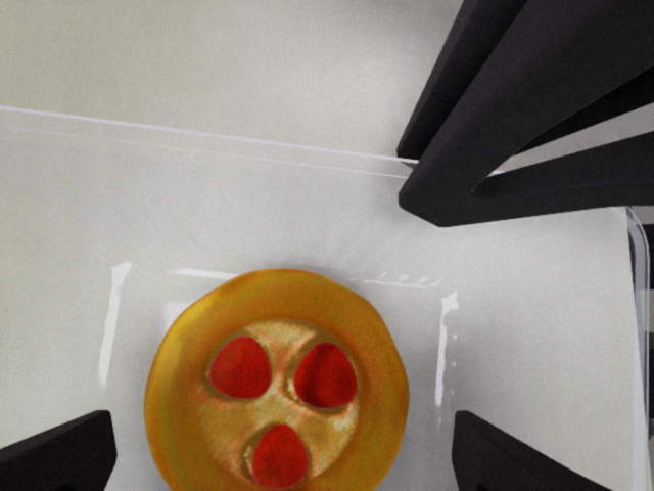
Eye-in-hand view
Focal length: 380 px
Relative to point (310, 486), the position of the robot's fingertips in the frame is higher.
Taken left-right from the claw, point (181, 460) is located 3 cm to the left.
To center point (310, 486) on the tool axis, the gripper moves 1 cm to the right and 2 cm down.
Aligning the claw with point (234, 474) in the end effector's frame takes 1 cm to the left and 2 cm down.
